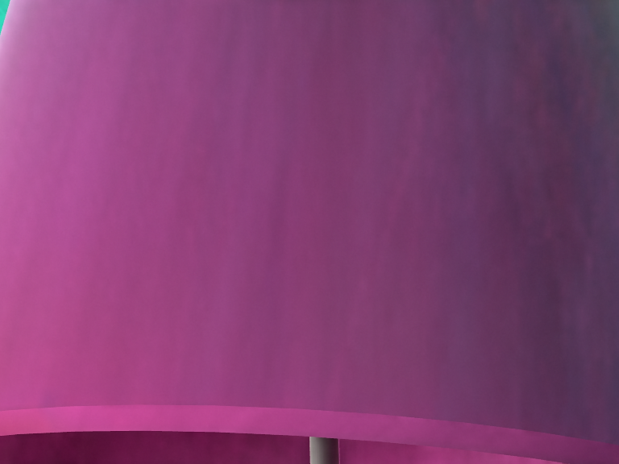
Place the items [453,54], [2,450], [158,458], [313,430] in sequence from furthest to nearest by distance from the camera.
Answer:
1. [158,458]
2. [2,450]
3. [453,54]
4. [313,430]

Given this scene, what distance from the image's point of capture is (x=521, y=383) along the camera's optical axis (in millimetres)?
82

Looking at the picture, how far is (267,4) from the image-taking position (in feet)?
0.330

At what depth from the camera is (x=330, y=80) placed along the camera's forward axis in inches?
3.74

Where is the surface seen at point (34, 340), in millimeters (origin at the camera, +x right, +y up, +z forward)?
(-25, -10, 88)

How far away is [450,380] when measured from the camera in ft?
0.264

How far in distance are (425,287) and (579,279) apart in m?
0.016

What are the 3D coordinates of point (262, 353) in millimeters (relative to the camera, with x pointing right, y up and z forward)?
(-4, -10, 81)

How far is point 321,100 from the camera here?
94mm

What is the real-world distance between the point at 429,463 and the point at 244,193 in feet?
0.322

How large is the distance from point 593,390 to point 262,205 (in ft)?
0.110

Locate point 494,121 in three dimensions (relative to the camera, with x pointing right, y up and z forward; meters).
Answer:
(0.018, 0.011, 0.096)

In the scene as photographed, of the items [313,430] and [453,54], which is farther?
[453,54]

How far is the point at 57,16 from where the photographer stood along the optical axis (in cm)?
11.2

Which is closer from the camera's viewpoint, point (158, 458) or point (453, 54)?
point (453, 54)

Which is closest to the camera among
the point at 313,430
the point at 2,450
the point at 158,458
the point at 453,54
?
the point at 313,430

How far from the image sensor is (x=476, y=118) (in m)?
0.096

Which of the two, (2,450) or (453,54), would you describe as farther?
(2,450)

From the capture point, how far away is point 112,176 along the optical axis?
0.094m

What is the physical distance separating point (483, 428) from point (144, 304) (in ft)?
0.101

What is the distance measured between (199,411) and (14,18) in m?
0.067

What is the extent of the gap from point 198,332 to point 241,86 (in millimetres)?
26

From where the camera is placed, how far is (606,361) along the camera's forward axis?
0.287 ft
